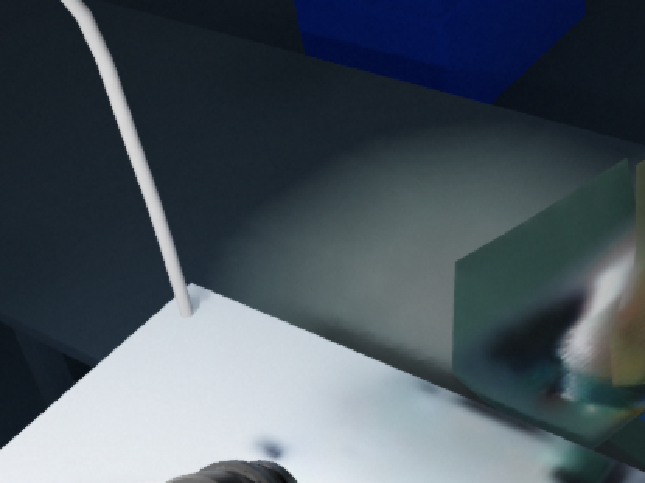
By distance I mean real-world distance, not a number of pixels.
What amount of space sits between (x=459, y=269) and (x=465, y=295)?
0.054 metres

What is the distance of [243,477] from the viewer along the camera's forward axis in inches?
28.42

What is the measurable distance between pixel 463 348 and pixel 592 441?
0.606 ft

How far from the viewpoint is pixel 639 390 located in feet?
3.994

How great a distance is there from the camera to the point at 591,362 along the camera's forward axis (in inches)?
47.82

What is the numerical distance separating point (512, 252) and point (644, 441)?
260 mm

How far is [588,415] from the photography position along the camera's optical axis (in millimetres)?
1204

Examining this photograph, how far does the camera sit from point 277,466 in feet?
2.587

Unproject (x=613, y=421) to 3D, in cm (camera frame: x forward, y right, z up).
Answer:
(120.4, 28.1, -17.4)

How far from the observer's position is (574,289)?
1318mm

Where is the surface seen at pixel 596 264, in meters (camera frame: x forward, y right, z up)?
(1.347, 0.295, -0.025)

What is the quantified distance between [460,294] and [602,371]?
0.230 metres

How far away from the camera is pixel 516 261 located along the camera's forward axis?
1.397 m

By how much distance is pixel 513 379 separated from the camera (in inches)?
48.81

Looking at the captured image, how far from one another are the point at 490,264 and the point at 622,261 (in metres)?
0.150

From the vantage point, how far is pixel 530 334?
1278mm

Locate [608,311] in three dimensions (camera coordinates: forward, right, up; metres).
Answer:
(1.272, 0.292, -0.071)

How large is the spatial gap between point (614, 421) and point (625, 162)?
415mm
